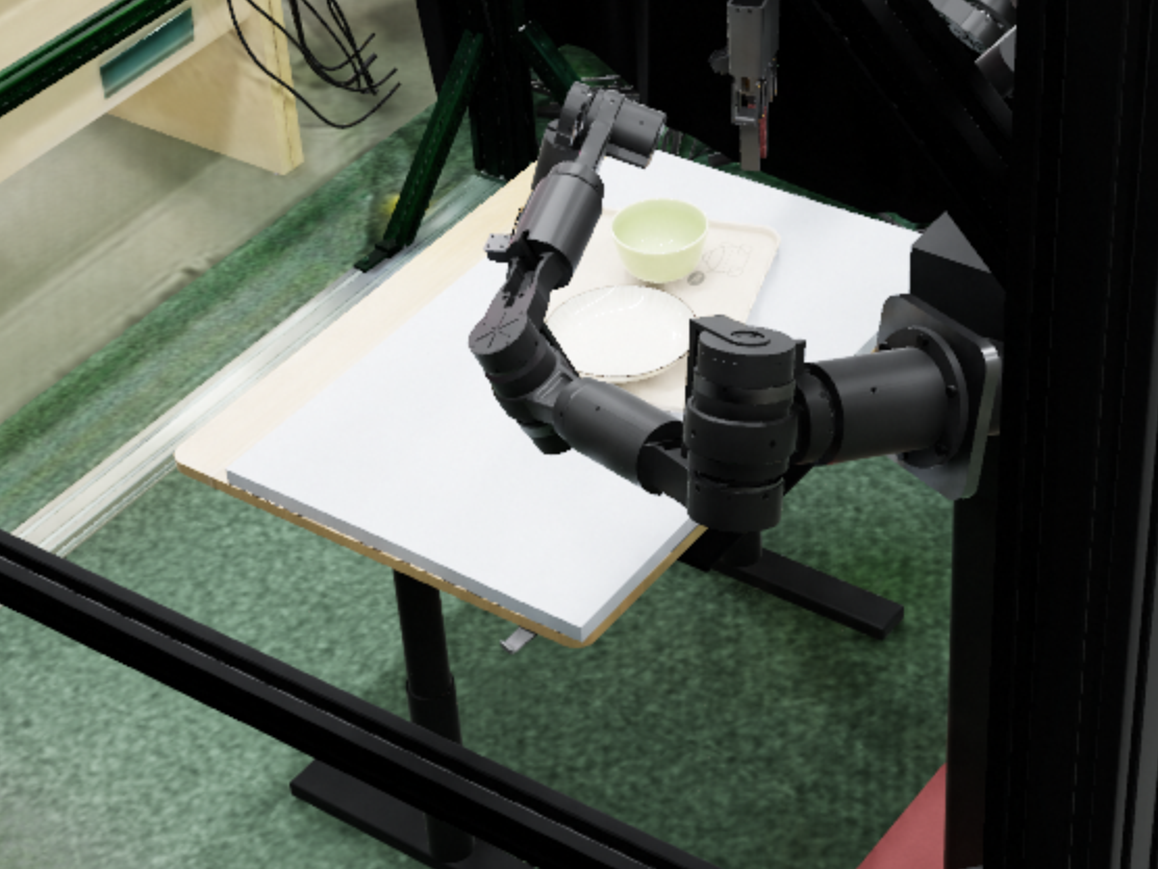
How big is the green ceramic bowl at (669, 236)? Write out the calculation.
Actual span ≈ 11.3 cm
Opposite edges: (612, 240), (705, 240)
Apparent span = 705 - 612 = 93 px
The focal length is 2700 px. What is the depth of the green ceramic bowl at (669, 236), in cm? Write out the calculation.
Distance = focal length · actual span / apparent span = 2700 · 11.3 / 93 = 328.1 cm
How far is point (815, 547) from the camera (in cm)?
384.6
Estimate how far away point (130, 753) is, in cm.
361.2
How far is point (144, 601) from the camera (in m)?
2.081
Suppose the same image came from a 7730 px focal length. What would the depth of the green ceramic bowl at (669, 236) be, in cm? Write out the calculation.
Distance = focal length · actual span / apparent span = 7730 · 11.3 / 93 = 939.2 cm
